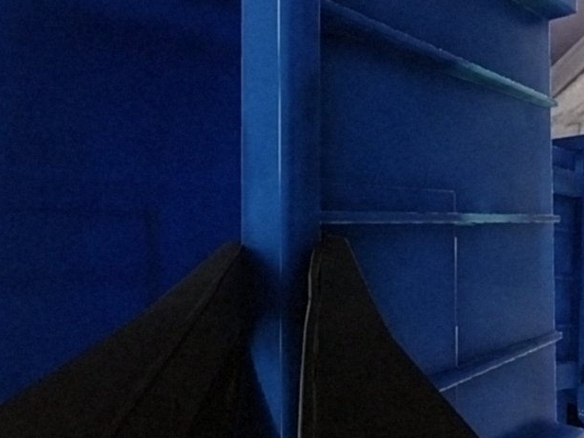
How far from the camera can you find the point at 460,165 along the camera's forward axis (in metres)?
0.134

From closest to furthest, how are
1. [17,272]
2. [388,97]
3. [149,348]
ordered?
1. [149,348]
2. [388,97]
3. [17,272]

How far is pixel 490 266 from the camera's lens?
143 mm

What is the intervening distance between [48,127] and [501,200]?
14.5 cm

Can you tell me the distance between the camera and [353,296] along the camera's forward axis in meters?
0.071

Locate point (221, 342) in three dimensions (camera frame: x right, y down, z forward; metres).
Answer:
(-0.009, 0.015, 0.076)

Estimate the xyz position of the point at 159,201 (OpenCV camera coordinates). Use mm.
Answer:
(-49, -7, 226)

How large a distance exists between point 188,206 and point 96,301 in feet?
0.157

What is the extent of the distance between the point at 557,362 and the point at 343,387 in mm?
399

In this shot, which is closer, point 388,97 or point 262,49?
point 262,49

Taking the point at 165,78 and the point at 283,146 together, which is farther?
the point at 165,78

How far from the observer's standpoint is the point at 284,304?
8.5 centimetres

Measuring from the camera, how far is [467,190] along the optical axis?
0.444ft

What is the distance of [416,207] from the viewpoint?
0.119 meters

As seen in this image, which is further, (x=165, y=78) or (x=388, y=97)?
(x=165, y=78)

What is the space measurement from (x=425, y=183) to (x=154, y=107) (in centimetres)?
13.3

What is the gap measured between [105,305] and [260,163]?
0.476 ft

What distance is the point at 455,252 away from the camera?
128 millimetres

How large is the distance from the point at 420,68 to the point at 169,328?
83 millimetres

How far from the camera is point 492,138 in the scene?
14.4 cm

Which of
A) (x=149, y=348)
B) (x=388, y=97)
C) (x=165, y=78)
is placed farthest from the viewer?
(x=165, y=78)

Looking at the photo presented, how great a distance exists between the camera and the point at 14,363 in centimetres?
19.7

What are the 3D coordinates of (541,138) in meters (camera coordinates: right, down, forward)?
(0.071, -0.023, 0.163)
